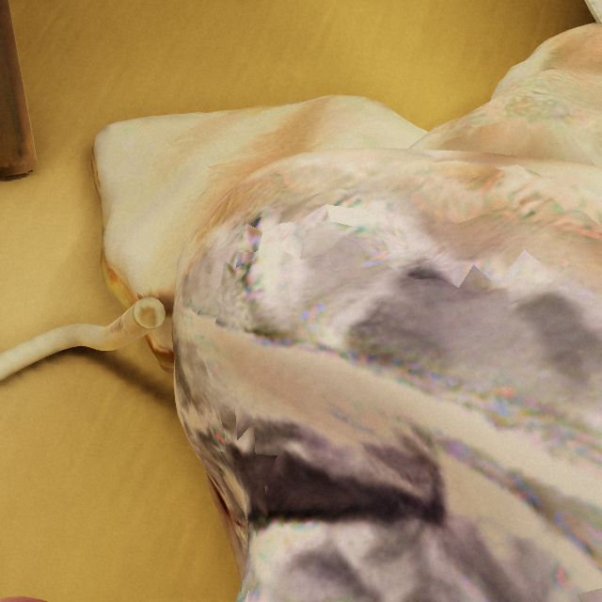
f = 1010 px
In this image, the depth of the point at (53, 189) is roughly 31 centimeters.
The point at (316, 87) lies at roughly 34 centimeters from the camera.
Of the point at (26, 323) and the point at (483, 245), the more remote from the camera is the point at (26, 323).
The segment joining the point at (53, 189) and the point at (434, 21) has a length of 15 centimeters.
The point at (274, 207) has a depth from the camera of 18 centimeters.
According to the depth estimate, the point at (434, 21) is 36 centimeters from the camera.
